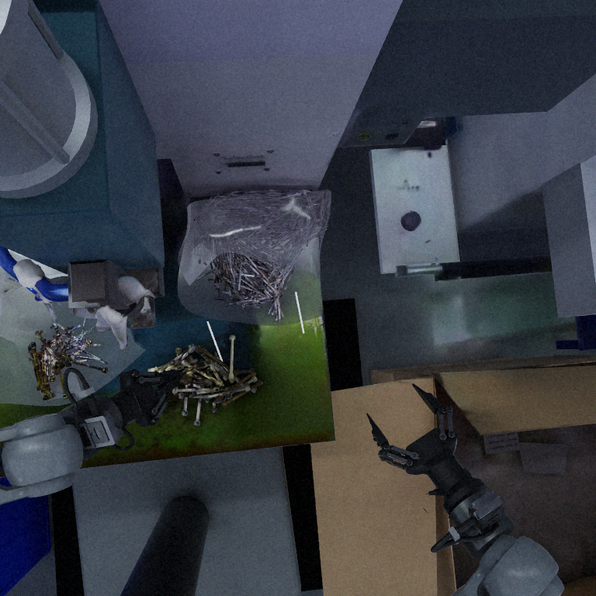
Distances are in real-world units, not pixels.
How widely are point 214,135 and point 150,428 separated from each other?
543 mm

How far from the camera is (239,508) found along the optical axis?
1623 millimetres

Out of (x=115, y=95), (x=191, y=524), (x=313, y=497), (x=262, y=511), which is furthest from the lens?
(x=313, y=497)

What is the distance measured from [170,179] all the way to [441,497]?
2.797ft

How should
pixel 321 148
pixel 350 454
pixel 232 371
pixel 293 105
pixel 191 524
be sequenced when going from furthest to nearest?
pixel 191 524
pixel 350 454
pixel 232 371
pixel 321 148
pixel 293 105

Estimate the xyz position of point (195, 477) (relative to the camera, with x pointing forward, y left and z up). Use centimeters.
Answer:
(162.0, 27.5, -48.5)

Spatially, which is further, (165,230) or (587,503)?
(587,503)

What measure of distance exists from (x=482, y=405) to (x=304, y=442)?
344 millimetres

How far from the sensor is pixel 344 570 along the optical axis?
1211 mm

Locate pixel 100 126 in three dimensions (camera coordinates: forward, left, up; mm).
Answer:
(470, 154, 134)

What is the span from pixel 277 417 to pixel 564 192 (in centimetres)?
70.6

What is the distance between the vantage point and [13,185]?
0.438 m

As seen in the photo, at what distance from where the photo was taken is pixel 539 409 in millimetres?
1113

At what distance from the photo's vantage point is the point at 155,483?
1.609 meters

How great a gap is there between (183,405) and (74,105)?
724 millimetres

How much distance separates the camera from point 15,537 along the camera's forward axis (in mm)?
1570

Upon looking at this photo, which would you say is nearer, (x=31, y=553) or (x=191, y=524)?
(x=191, y=524)

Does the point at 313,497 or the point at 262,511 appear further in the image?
the point at 313,497

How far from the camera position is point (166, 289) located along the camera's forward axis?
1097 millimetres

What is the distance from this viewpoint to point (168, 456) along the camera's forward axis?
1.071m

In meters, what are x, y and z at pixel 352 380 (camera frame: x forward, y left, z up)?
(1.939, -0.177, -0.267)

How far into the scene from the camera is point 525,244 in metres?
1.773

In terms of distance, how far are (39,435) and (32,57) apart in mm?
511
